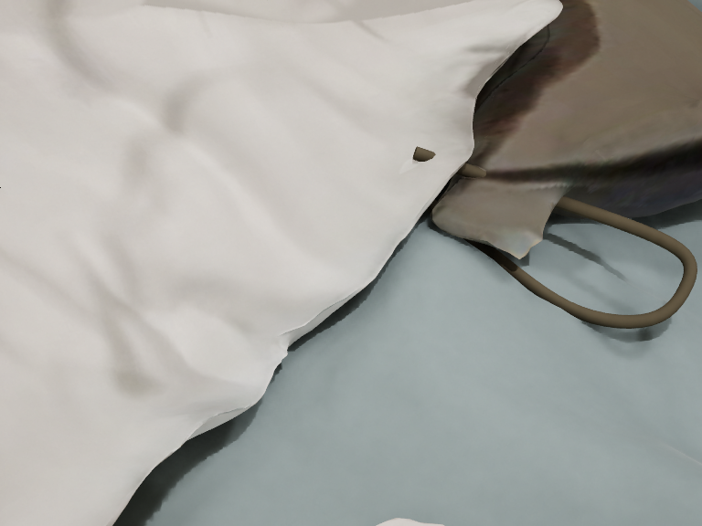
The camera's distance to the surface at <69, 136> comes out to 44.7 cm.
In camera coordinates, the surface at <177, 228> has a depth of 44.3 cm.
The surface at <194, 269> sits 44.1 cm from the camera.
